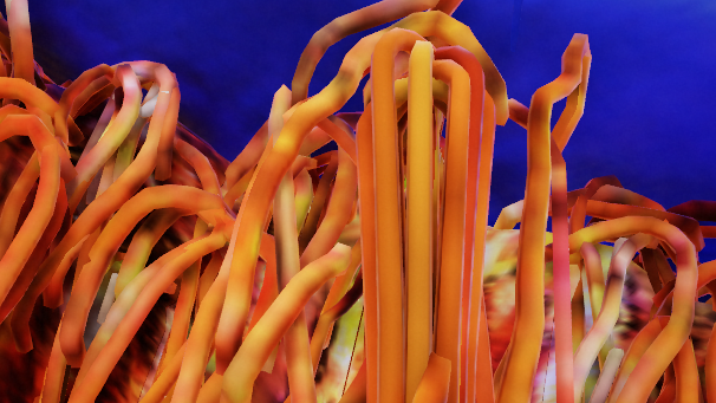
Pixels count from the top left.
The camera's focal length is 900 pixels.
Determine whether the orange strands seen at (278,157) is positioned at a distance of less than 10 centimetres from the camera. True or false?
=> False
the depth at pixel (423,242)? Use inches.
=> About 6.4 inches
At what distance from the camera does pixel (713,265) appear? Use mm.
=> About 267 millimetres
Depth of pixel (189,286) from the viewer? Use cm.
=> About 26.1 centimetres
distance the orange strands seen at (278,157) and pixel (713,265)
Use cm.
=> About 14.2 centimetres
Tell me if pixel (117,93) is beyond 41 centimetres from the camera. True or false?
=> False
